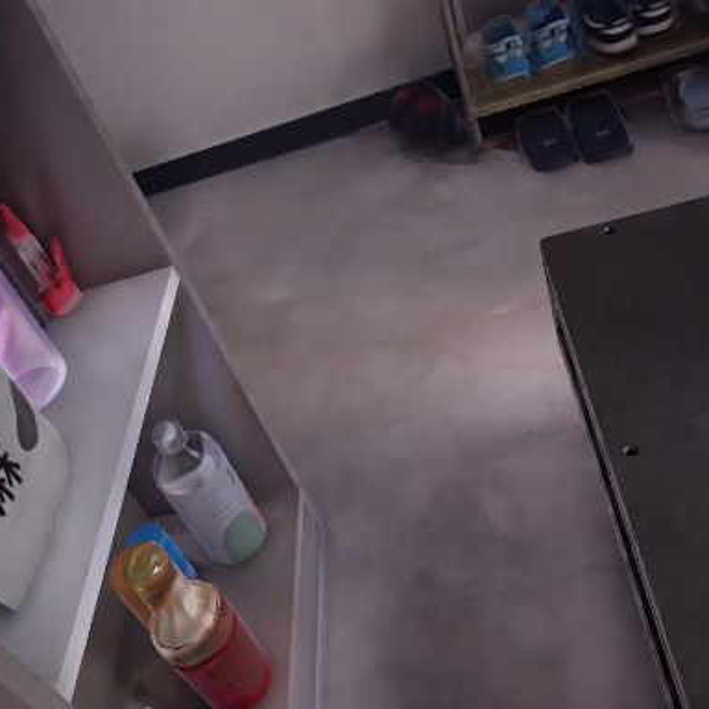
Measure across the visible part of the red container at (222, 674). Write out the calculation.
Real span ~ 7.8 cm
Edges: (199, 695), (258, 643)
Apparent span = sqrt((258 - 199)**2 + (695 - 643)**2) = 79 px
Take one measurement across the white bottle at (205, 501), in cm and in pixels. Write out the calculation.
Real span ~ 8.2 cm
Edges: (181, 518), (239, 479)
Apparent span = sqrt((239 - 181)**2 + (518 - 479)**2) = 70 px
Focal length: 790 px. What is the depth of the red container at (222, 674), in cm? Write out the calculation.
Distance = focal length * real span / apparent span = 790 * 7.8 / 79 = 78.0 cm
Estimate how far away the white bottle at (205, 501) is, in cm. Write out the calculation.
Distance = focal length * real span / apparent span = 790 * 8.2 / 70 = 92.5 cm
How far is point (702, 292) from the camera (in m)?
0.626
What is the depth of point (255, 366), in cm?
141.6
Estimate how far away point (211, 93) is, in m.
1.919
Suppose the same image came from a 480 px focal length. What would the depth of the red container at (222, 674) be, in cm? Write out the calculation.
Distance = focal length * real span / apparent span = 480 * 7.8 / 79 = 47.4 cm
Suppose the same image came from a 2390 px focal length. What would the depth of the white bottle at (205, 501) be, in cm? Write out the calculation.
Distance = focal length * real span / apparent span = 2390 * 8.2 / 70 = 280.0 cm
